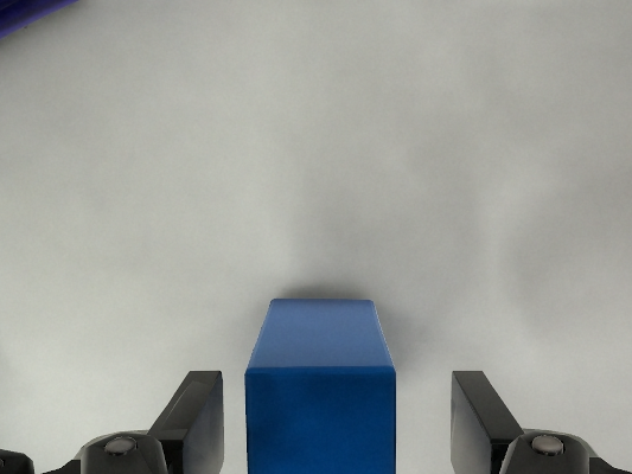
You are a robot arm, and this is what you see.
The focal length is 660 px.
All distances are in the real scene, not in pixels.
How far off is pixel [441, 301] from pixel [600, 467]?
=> 8.6 centimetres
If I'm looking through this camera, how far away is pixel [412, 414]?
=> 19.2 centimetres
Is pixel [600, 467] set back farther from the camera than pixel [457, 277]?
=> no
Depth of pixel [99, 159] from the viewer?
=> 18.5 centimetres
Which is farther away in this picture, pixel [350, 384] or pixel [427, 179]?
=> pixel [427, 179]
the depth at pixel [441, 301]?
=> 18.7 centimetres
